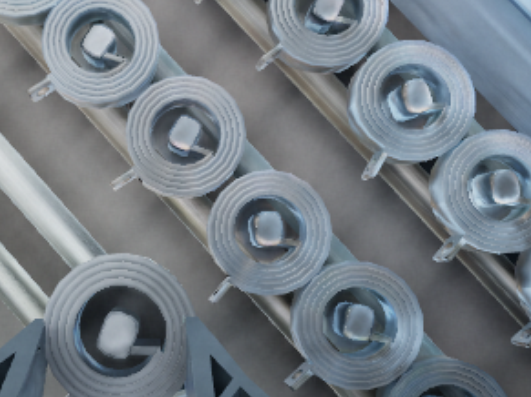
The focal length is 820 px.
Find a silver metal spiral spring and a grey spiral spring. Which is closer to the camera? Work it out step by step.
Silver metal spiral spring: at (123, 70), depth ≈ 14.5 cm
Grey spiral spring: at (141, 334), depth ≈ 11.5 cm
Comparison: 11.5 < 14.5
Closer to the camera: grey spiral spring
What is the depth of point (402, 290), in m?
0.140
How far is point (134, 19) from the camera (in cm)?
14.6
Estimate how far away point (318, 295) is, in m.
0.140
